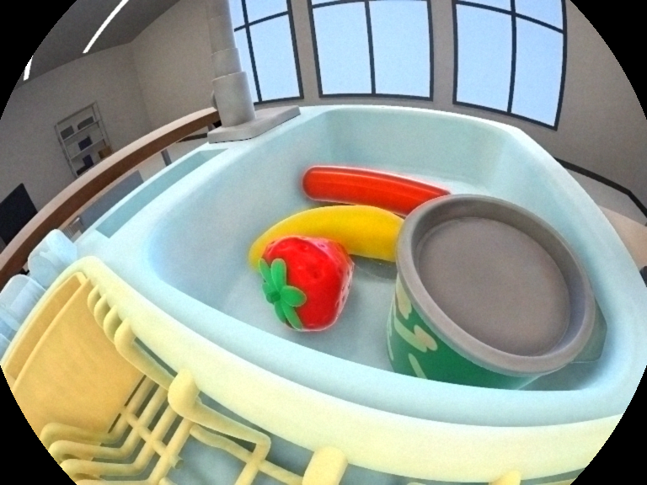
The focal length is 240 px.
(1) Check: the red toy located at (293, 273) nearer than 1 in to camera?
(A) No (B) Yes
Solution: A
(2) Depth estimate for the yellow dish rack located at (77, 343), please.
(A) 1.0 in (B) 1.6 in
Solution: B
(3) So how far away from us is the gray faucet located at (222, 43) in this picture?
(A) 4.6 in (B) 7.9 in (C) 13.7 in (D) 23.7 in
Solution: A
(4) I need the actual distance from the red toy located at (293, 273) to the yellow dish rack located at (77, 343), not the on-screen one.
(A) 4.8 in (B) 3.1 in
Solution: B
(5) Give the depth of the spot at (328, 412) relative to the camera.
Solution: 1.0 in.
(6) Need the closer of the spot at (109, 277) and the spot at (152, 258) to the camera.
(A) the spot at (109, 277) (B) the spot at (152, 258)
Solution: A
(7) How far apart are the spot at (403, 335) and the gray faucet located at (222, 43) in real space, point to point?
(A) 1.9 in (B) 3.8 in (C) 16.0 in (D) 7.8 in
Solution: D
